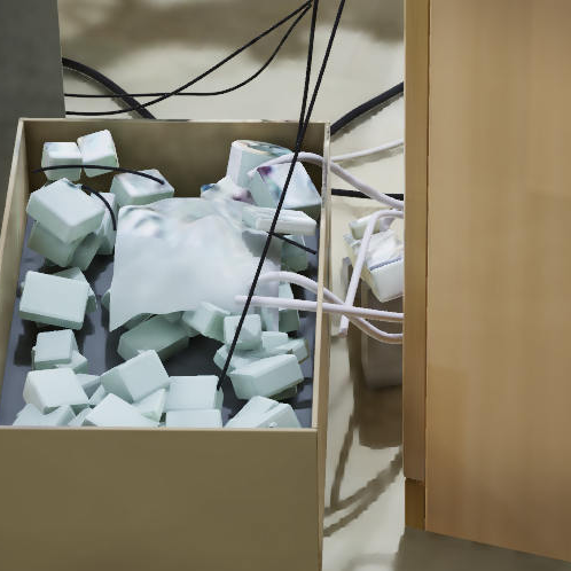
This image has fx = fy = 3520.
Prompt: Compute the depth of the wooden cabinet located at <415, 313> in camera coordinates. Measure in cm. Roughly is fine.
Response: It's about 248cm away.

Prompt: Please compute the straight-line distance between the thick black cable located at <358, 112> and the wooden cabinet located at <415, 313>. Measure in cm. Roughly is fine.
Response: I get 54cm.

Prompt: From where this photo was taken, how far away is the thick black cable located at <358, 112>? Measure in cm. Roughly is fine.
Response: 299cm or so.

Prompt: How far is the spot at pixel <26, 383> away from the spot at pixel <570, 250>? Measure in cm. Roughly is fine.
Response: About 41cm apart.

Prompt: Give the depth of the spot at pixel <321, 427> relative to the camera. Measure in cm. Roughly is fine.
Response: Roughly 254cm.

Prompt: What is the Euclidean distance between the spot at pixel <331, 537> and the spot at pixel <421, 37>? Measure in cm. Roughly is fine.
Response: Estimated: 45cm.

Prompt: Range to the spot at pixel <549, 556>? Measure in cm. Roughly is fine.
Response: Roughly 258cm from the viewpoint.

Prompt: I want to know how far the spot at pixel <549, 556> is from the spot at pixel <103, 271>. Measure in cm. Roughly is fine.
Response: Around 41cm.

